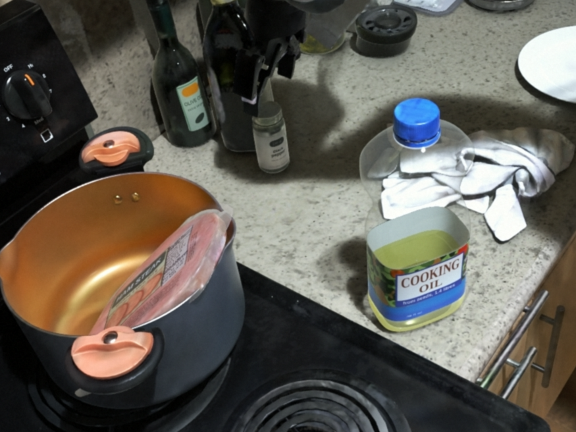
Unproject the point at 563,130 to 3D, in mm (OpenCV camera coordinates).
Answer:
(393, -122, 1039)

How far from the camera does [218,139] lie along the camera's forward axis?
3.678 feet

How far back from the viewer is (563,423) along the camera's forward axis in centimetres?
164.7

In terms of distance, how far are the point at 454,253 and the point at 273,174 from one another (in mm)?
369

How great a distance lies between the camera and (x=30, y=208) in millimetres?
840

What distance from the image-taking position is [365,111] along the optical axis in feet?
3.70

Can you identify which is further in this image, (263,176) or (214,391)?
(263,176)

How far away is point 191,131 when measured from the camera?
3.584 ft

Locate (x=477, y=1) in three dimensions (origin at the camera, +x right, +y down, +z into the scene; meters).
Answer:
(0.338, -0.382, 1.299)

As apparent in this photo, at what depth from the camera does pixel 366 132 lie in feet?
3.58

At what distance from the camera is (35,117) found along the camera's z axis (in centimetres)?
77.5

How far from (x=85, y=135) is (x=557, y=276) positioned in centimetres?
72.0

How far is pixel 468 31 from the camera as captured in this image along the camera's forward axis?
1.26m

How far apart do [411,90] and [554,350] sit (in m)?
0.47

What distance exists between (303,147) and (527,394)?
60.6 cm

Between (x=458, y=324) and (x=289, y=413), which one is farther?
(x=458, y=324)

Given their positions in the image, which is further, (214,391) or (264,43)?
(264,43)
